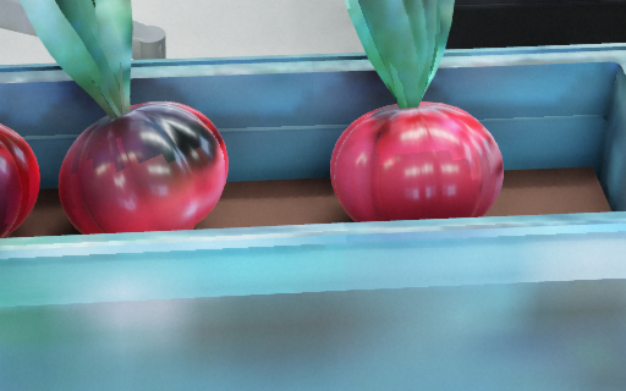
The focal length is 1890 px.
In the real scene, the point at (x=248, y=317) and the point at (x=399, y=0) are separated by 10.2 centimetres, point to point.
The straight-line distance between the point at (x=270, y=33) and the point at (x=16, y=72) is 147.3 centimetres.
By my estimate, the point at (x=346, y=279) is 51.8 centimetres from the camera.
The distance between the lens and the point at (x=98, y=363) is 53.1 centimetres.
The direct distance between the point at (x=111, y=92) and the point at (x=346, y=279) works out to 9.2 centimetres.
